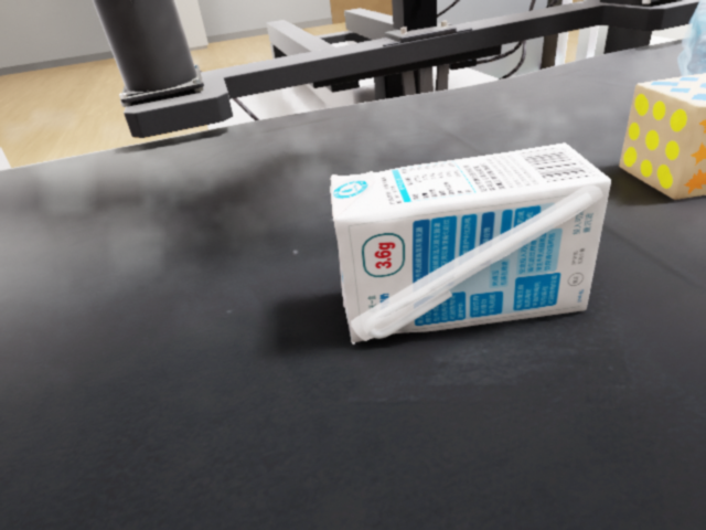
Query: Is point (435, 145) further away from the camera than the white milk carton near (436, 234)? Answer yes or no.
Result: yes
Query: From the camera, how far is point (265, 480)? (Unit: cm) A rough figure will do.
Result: 16 cm
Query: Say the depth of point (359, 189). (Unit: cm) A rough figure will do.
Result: 19 cm
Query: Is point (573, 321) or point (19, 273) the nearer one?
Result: point (573, 321)
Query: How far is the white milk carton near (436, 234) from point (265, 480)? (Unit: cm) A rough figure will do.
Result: 11 cm
